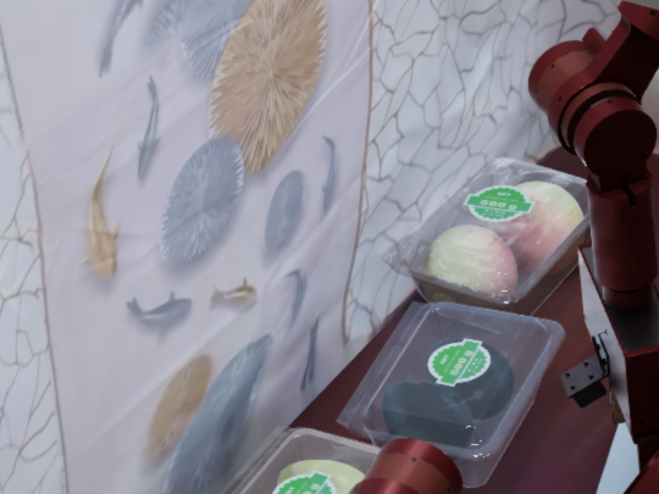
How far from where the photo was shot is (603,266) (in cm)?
271.8

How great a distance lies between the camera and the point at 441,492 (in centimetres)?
237.2

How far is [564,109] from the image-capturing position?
8.774 ft

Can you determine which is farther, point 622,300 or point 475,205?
point 475,205

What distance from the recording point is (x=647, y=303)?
8.996 ft

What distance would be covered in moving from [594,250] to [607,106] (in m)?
0.122

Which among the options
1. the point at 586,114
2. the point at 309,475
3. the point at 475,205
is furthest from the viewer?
the point at 475,205

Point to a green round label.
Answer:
(510, 203)

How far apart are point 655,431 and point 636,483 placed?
1.956 feet

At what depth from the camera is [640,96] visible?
269.3 cm

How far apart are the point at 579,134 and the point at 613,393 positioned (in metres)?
0.278

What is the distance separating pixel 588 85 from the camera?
267.1 cm

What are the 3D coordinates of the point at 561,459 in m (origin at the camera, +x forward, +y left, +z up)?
(2.992, -0.186, -0.170)

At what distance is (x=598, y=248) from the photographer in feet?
8.896

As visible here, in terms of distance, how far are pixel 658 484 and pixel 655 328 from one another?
589 millimetres

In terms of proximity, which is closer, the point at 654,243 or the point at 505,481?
the point at 654,243

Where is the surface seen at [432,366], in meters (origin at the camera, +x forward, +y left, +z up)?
(2.984, -0.082, -0.095)

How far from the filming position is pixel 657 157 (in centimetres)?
329.8
